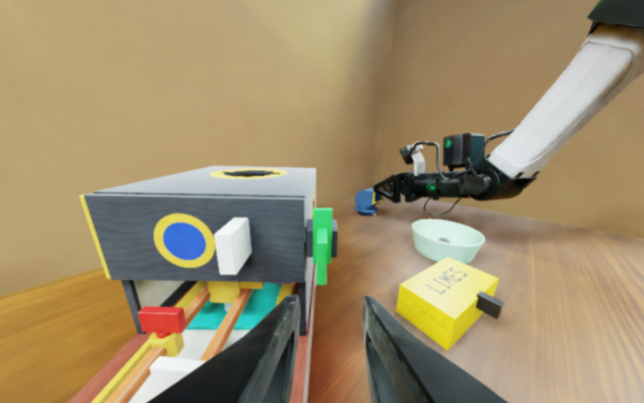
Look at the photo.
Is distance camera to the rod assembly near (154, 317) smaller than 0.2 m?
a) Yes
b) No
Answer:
a
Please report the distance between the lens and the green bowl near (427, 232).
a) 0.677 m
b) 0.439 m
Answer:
b
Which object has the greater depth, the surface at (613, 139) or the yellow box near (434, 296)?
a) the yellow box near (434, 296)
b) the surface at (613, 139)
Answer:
b
